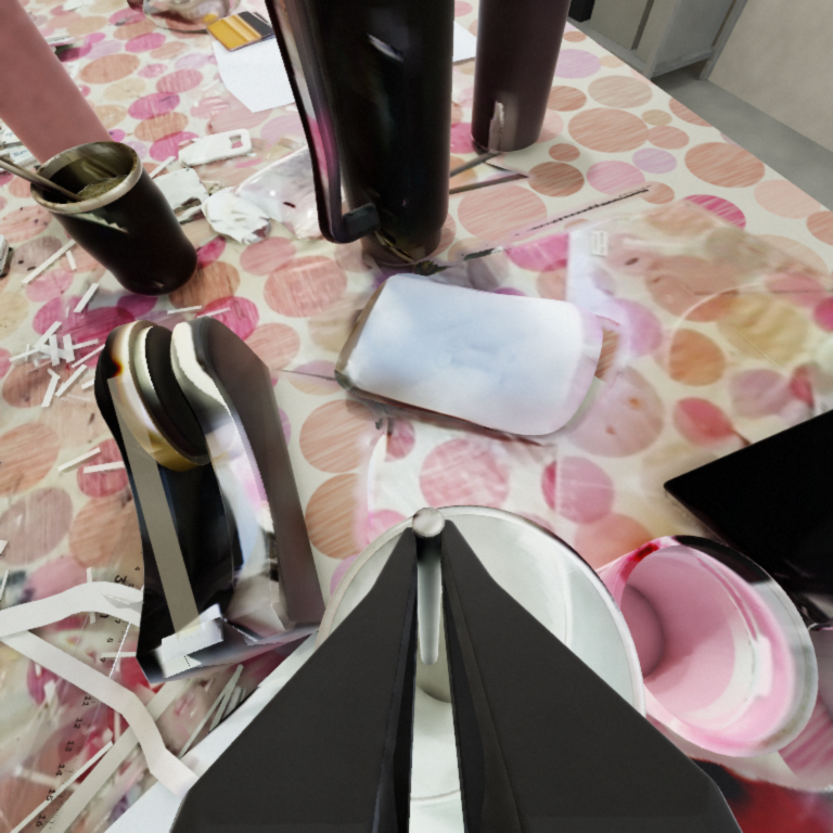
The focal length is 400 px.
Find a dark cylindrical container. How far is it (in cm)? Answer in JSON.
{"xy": [521, 66], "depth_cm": 37.2}
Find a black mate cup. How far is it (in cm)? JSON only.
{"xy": [135, 219], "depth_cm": 30.5}
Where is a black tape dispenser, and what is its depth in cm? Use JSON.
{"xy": [183, 381], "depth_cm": 21.6}
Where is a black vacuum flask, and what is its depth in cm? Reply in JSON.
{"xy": [379, 113], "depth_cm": 25.6}
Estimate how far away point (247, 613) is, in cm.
18.6
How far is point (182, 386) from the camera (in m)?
0.217
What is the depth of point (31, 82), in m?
0.352
